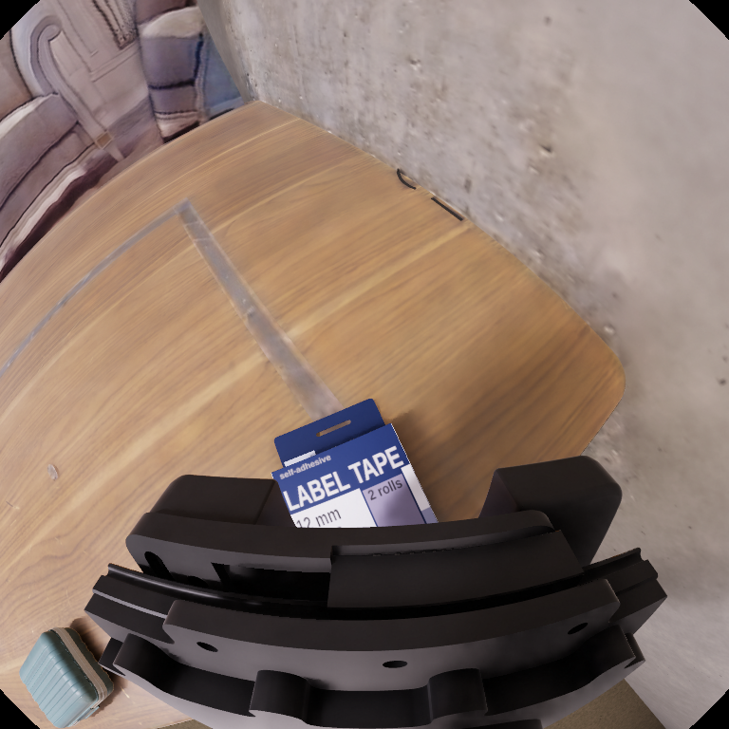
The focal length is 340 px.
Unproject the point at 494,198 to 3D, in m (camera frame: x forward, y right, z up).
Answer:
(0.268, 0.119, 0.152)

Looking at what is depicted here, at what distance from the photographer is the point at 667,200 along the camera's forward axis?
0.428ft

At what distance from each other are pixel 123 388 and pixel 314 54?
0.452m

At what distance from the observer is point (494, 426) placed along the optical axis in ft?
0.743

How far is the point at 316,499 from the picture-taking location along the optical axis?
0.589ft

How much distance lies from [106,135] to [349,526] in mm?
669

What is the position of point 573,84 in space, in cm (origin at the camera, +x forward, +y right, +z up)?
(13.2, 13.4, 17.9)

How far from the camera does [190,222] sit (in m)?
0.336

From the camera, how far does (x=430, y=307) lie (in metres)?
0.269

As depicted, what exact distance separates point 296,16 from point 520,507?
52.5 centimetres

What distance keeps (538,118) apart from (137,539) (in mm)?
290

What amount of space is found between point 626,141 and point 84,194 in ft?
2.477

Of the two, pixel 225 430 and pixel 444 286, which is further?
pixel 444 286

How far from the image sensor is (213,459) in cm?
22.7

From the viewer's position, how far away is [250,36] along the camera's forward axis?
0.358 m

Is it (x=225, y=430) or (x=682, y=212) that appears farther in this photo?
(x=225, y=430)

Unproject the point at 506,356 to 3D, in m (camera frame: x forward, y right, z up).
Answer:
(0.248, 0.111, 0.006)

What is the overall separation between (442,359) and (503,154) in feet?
0.592

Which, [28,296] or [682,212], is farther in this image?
[28,296]

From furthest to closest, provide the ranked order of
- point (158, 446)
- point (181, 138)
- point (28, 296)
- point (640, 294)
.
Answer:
point (181, 138) > point (28, 296) > point (158, 446) > point (640, 294)

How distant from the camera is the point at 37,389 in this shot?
261 millimetres

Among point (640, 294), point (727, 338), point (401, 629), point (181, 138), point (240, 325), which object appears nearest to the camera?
point (401, 629)

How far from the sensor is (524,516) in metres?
0.036
